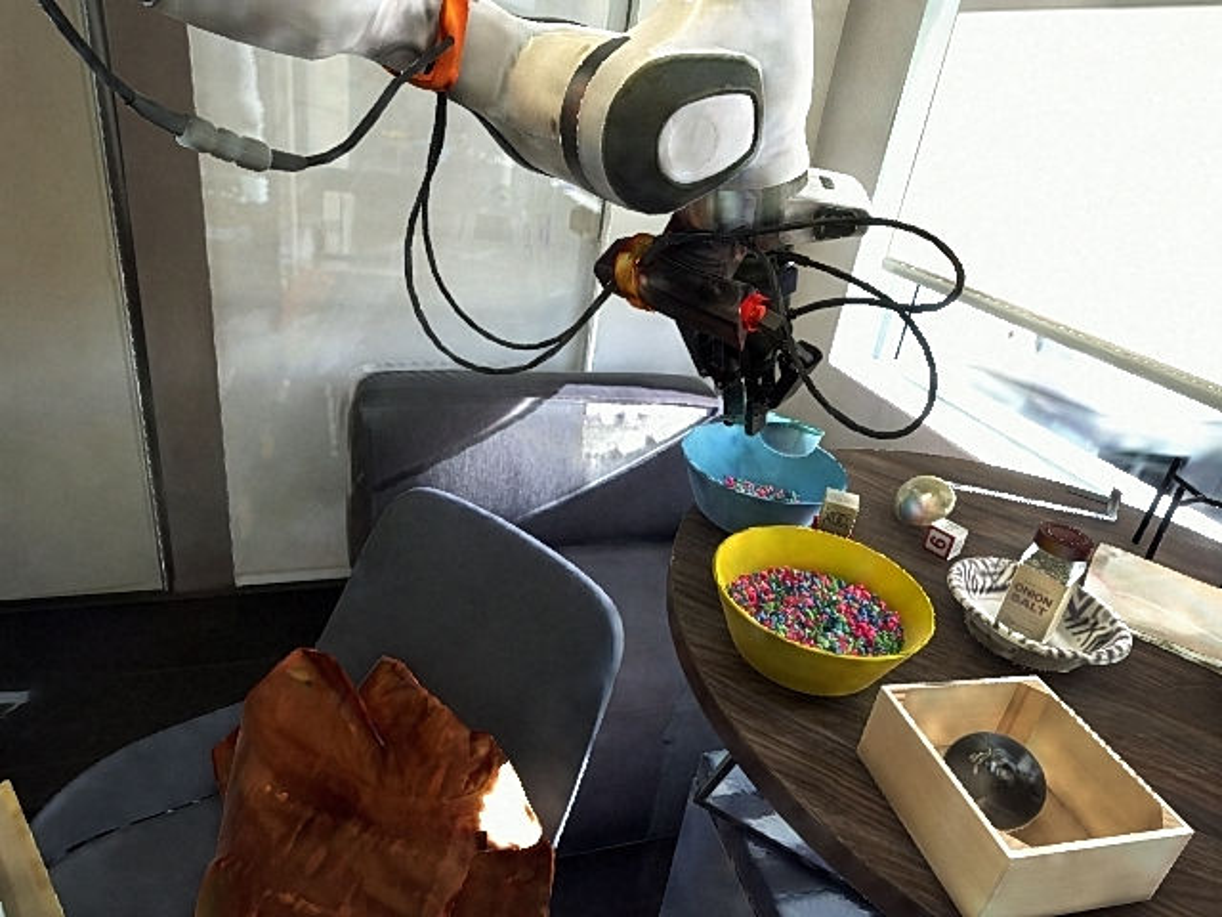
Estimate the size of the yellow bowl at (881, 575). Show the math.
Real size: about 16.2 cm
Opposite edges: (714, 578), (920, 647)
Size in the image = sqrt((920 - 714)^2 + (647 - 578)^2) = 217 px
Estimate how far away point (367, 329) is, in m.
1.957
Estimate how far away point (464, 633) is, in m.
1.206
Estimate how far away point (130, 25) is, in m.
1.529
